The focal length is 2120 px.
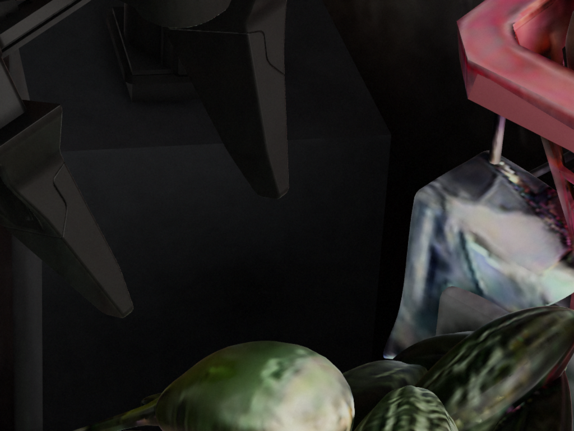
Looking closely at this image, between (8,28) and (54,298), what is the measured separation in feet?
1.173

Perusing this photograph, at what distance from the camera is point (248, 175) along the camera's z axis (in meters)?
0.589

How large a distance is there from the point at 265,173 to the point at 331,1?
46.0 cm

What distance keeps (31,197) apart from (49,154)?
1.2 centimetres

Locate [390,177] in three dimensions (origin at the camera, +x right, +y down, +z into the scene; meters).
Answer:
(0.051, -0.019, 1.040)

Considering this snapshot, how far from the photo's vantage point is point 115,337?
2.863ft

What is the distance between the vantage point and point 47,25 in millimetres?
532

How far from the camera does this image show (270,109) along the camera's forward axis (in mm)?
573

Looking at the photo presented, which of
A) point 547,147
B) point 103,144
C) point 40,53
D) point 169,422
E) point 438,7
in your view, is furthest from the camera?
point 438,7

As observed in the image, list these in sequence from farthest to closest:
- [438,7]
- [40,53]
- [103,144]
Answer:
[438,7]
[40,53]
[103,144]

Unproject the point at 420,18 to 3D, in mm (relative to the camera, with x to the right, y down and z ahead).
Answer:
(63, -93, 997)

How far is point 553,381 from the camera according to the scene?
63.5 centimetres

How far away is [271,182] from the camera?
0.583m

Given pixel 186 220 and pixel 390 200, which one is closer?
pixel 186 220

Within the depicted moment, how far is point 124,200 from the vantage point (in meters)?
0.841

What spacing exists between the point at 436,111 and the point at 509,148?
0.140 ft

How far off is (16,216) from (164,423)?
108 millimetres

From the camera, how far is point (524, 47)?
0.639m

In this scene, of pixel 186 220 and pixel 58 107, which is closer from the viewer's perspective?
pixel 58 107

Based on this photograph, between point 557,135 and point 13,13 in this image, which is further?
point 557,135

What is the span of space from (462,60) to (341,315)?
0.847 feet

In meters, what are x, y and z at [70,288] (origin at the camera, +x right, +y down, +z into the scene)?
(-0.087, 0.030, 0.856)

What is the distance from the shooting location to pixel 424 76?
3.305 ft
